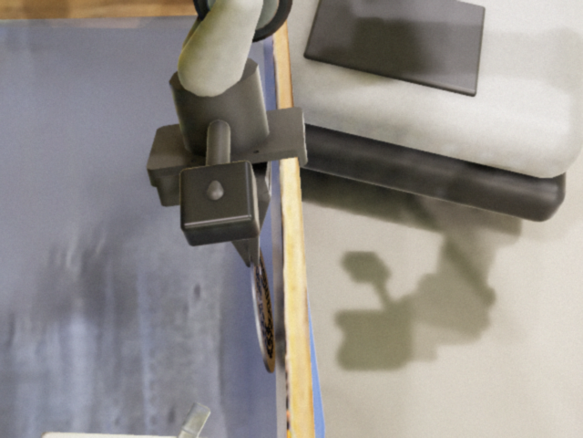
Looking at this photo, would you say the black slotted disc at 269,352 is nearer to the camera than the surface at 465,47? Yes
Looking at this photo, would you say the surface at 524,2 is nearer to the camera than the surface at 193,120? No
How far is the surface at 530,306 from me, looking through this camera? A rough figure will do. 39 in
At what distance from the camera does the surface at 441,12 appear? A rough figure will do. 38 in
